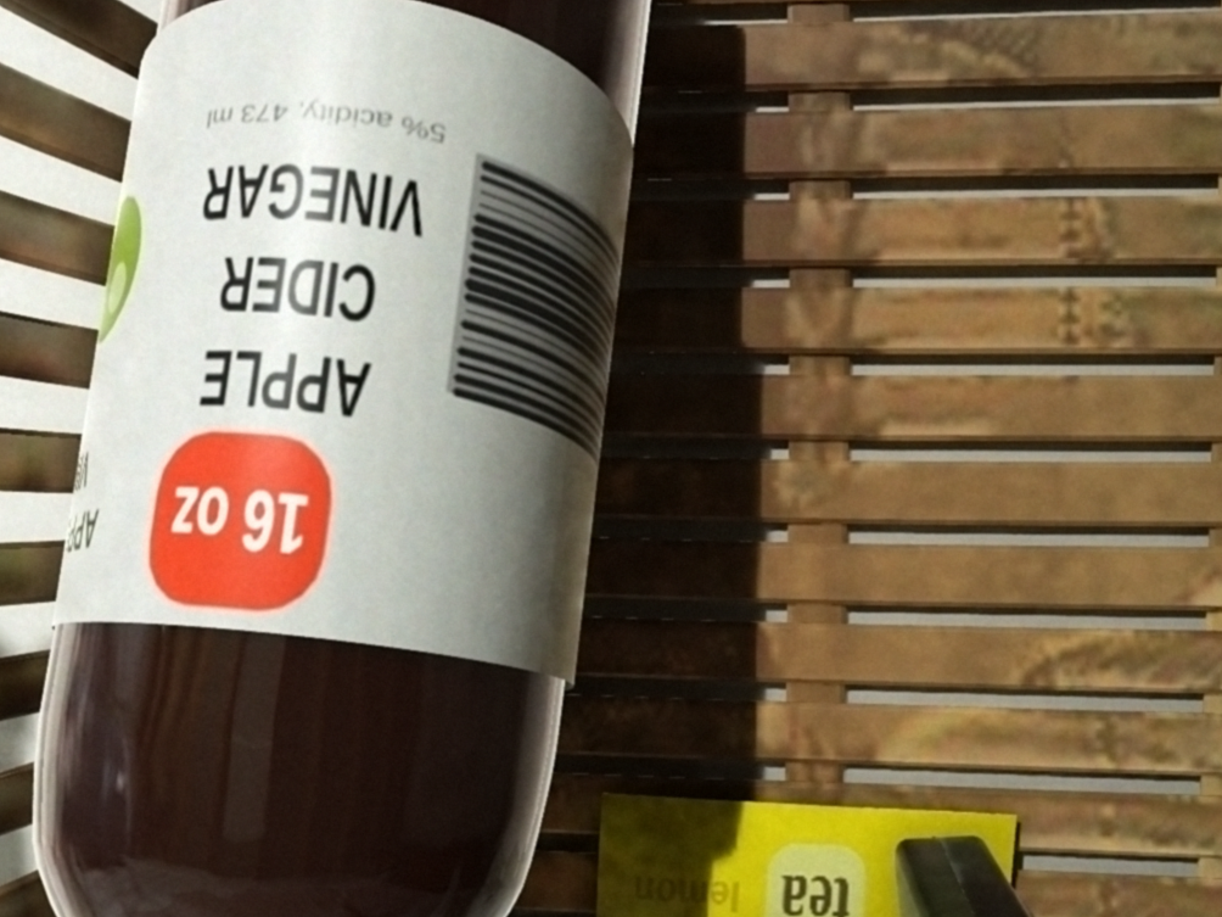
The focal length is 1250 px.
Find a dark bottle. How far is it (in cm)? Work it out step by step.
Pixel: (424, 256)
Endpoints: (69, 516), (586, 575)
Apparent size = sqrt((586 - 69)**2 + (575 - 516)**2) = 520 px
Physical size ~ 5.6 cm
Distance from the camera = focal length * physical size / apparent size = 1250 * 5.6 / 520 = 13.5 cm
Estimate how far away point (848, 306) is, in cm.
18.8
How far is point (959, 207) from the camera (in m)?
0.186
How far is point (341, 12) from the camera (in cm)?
12.8
